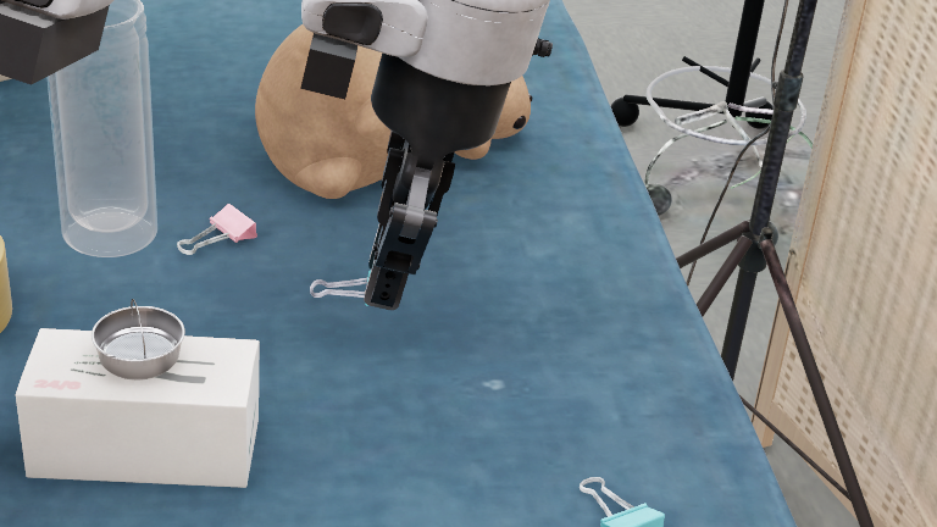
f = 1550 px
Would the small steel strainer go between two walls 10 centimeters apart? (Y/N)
Y
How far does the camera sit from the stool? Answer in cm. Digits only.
251.6
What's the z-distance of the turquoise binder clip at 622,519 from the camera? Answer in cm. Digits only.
87.0
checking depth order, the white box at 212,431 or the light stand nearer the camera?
white box
